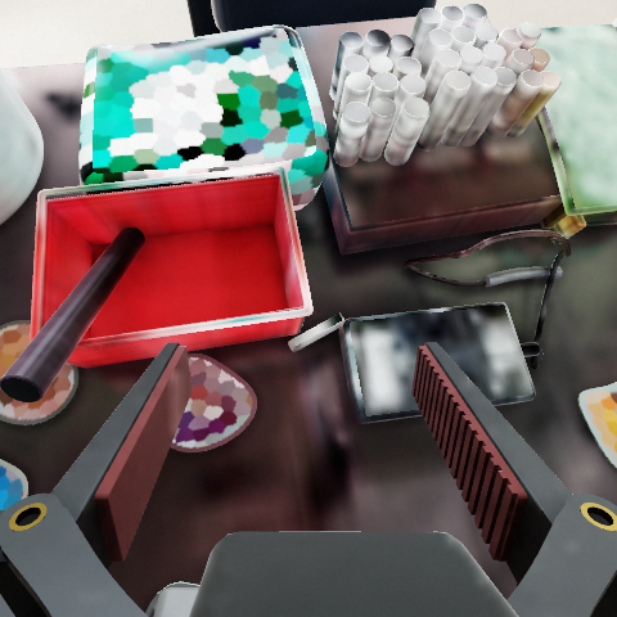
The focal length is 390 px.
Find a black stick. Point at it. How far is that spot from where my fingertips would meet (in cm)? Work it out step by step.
Where the fingertips would meet: pixel (301, 351), depth ~ 16.5 cm
Black stick: pixel (34, 363), depth ~ 16.0 cm
Forward = object depth - fingertip depth = 16.0 - 16.5 = -0.5 cm
Right of the fingertips ~ -10.9 cm
Down from the fingertips ~ 0.4 cm
Distance = sqrt(forward**2 + right**2 + down**2) = sqrt((-0.5)**2 + (-10.9)**2 + 0.4**2) = 10.9 cm
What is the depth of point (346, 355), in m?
0.237
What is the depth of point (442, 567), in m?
0.031
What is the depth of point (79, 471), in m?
0.089
